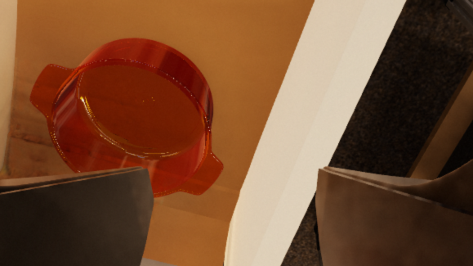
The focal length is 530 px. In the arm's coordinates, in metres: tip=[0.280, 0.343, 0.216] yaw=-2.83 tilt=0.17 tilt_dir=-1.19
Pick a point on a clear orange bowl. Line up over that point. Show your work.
Clear orange bowl: pixel (109, 91)
Going straight down, the gripper lands: above the image
Gap right in the image: about -0.083 m
Gap up in the image: about -0.061 m
Image right, in the arm's axes = (cos(yaw), sin(yaw)) = (cos(-2.83), sin(-2.83)) = (-0.952, -0.307)
Image up, in the arm's axes = (-sin(yaw), cos(yaw)) = (0.307, -0.952)
Move = gap right * image right + gap up * image up = -0.083 * (-0.952, -0.307) + (-0.061) * (0.307, -0.952) = (0.060, 0.084) m
New position = tip + move = (0.280, 0.343) + (0.060, 0.084) = (0.340, 0.427) m
Length of the move = sqrt(0.060^2 + 0.084^2) = 0.103 m
Already lined up (within 0.02 m)? 0.103 >= 0.02, so no
